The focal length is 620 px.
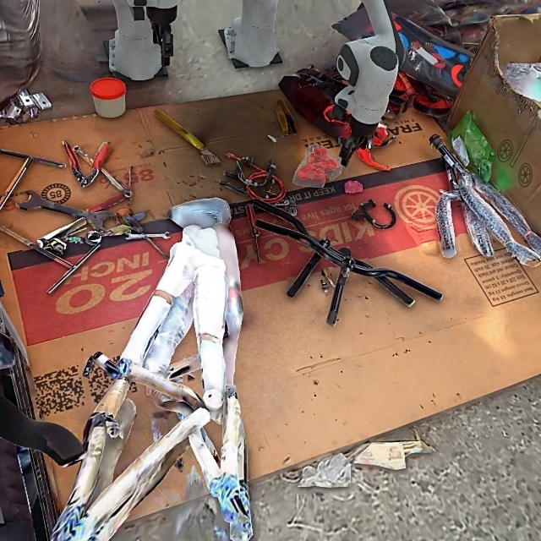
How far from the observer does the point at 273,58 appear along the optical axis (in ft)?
6.95

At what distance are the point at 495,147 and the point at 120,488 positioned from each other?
1453 mm

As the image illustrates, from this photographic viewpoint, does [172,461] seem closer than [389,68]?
Yes

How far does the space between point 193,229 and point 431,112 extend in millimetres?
927

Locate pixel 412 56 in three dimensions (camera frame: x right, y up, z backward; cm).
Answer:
(47.3, 71.2, -204.6)

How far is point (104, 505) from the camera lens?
105.3 cm

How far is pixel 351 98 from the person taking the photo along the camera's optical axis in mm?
1575

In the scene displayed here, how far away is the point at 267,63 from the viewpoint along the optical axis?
2100 millimetres

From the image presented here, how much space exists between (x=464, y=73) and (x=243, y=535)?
1675 mm

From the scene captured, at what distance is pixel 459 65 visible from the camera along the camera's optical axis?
6.980 feet

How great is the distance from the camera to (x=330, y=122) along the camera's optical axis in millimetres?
1929

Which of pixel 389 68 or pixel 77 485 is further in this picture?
pixel 389 68

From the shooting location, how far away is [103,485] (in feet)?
3.88

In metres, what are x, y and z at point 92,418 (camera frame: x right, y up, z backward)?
(-0.336, -0.279, -1.164)

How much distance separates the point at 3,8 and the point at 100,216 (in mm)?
655

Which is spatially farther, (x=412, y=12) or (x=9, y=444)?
(x=412, y=12)

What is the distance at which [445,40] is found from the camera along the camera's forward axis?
2130 mm
